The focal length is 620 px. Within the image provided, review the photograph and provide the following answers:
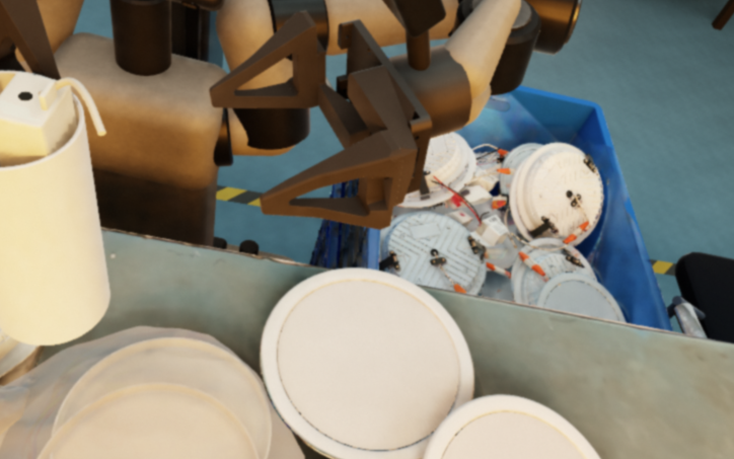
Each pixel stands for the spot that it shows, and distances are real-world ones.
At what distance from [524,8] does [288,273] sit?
0.30 metres

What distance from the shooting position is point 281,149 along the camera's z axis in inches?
29.64

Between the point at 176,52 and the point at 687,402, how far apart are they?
701 millimetres

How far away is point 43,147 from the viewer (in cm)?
28.5

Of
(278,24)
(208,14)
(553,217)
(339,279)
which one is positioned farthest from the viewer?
(553,217)

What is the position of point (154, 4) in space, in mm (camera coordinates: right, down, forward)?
(-213, -226, 628)

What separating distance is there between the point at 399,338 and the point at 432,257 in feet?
1.38

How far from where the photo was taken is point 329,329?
20.21 inches

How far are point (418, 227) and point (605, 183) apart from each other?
375mm

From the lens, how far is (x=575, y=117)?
1.20 metres

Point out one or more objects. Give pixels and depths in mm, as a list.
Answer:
- tilted downlight (560, 172): 1036 mm
- white cylinder (41, 166): 286 mm

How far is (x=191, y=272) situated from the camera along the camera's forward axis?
55.2 centimetres

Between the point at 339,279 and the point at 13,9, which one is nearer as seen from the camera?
the point at 13,9

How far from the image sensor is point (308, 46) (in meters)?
0.40

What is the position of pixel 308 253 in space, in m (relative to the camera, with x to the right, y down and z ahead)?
(-0.153, 0.064, 1.639)

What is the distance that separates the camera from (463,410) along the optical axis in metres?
0.47

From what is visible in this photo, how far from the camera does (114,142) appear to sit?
70.3cm

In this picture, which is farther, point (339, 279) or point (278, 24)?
point (278, 24)
